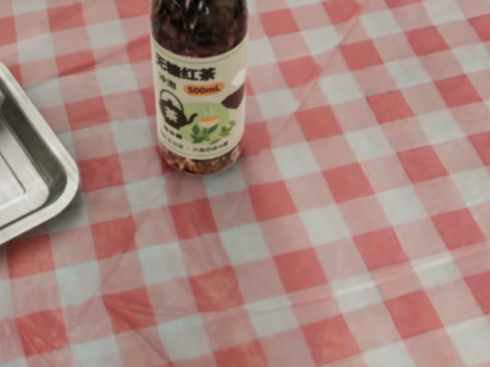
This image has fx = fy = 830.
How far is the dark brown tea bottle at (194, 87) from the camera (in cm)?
57.5
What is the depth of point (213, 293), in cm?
56.4
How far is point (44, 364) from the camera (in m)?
0.532
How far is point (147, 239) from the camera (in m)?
0.590
